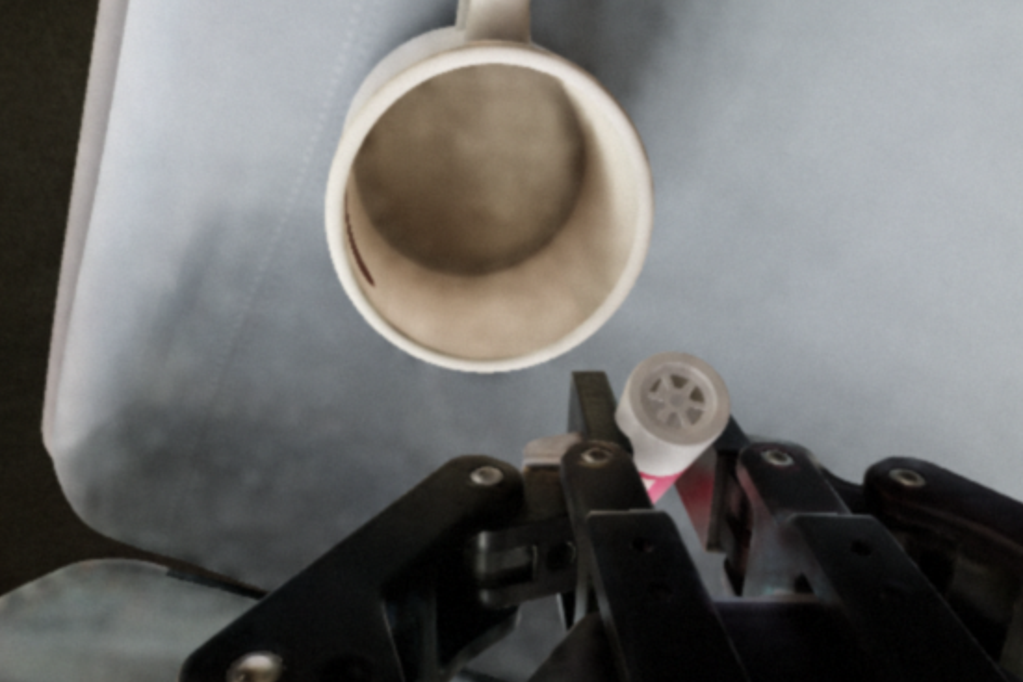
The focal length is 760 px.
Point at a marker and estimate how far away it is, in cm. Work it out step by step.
Position in the image: (663, 394)
Opposite edges: (627, 383), (701, 453)
Size in the image = sqrt((701 - 627)^2 + (453 - 383)^2) = 102 px
Physical size: about 1.7 cm
Distance from the camera = focal length * physical size / size in the image = 760 * 1.7 / 102 = 12.7 cm
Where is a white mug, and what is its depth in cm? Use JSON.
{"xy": [546, 203], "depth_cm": 30.1}
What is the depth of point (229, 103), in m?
0.265
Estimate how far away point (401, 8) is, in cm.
27.2
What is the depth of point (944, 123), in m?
0.291
